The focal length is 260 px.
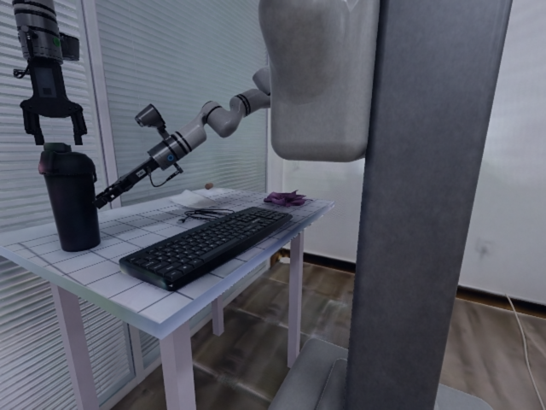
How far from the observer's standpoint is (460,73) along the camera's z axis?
351 mm

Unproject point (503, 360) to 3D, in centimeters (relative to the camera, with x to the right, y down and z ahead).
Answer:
(107.9, 72.8, 121.4)

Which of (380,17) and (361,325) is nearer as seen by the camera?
(380,17)

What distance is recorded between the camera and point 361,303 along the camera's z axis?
487mm

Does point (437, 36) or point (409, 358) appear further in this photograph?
point (409, 358)

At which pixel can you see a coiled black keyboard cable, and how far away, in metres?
(209, 212), 0.826 metres

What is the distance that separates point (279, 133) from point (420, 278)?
34.4cm

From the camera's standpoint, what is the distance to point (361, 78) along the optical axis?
1.306ft

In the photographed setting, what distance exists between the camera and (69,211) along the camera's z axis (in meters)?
0.52

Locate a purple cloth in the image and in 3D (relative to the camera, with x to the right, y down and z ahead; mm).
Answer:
(299, 202), at (97, -11, 965)

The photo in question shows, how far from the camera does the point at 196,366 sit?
116.8 cm

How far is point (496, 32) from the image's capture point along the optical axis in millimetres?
326

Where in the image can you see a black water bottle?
[71,205]

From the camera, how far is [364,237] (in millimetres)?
459

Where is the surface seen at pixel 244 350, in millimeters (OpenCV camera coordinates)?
(-138, 704, 1256)

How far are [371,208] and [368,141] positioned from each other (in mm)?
113

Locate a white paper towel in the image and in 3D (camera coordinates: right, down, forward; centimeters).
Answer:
(191,197), at (-30.9, -2.8, 98.5)

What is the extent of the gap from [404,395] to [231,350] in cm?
95.7

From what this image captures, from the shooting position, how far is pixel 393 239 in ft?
1.43

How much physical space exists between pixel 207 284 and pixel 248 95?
0.50 m

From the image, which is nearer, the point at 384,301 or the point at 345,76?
the point at 345,76
